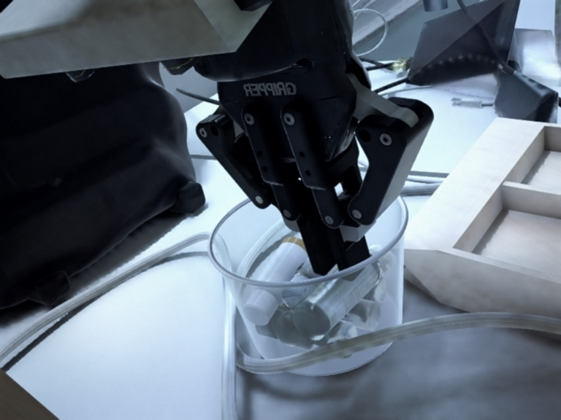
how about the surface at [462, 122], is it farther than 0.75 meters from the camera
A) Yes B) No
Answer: B
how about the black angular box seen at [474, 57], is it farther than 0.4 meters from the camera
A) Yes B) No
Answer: A
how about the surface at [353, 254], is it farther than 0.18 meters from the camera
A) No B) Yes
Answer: B
